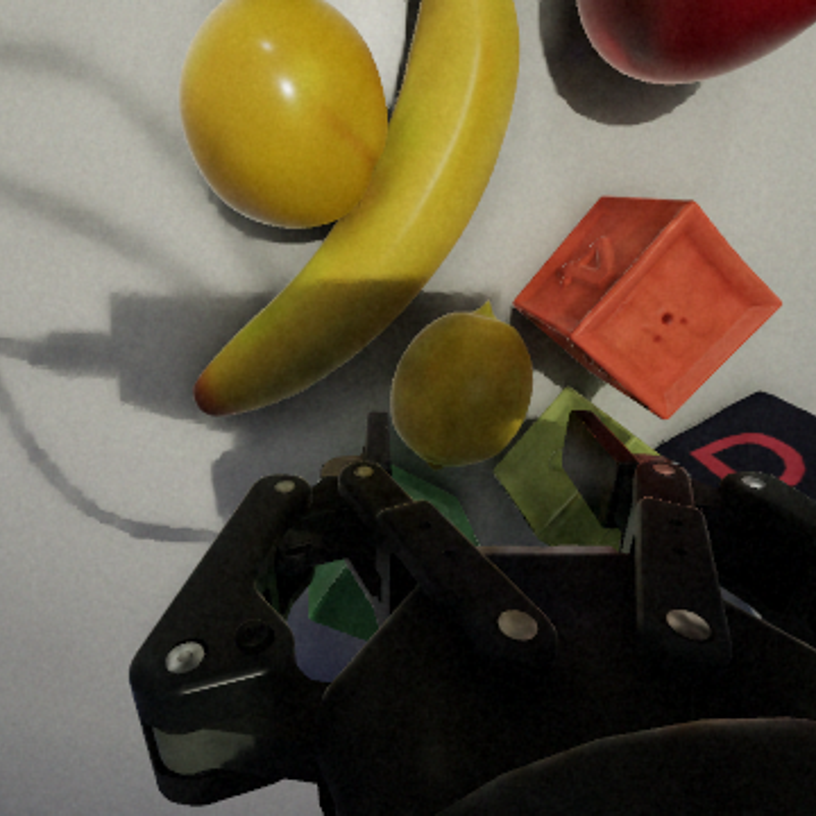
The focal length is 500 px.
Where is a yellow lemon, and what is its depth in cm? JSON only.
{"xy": [479, 391], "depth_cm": 16.7}
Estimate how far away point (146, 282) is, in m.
0.188
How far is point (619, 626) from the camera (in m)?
0.082
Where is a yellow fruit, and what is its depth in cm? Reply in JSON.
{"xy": [277, 75], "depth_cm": 12.2}
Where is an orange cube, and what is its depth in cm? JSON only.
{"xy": [647, 325], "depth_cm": 16.6}
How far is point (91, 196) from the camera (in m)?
0.174
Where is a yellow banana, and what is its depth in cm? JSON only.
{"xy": [474, 100], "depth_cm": 14.5}
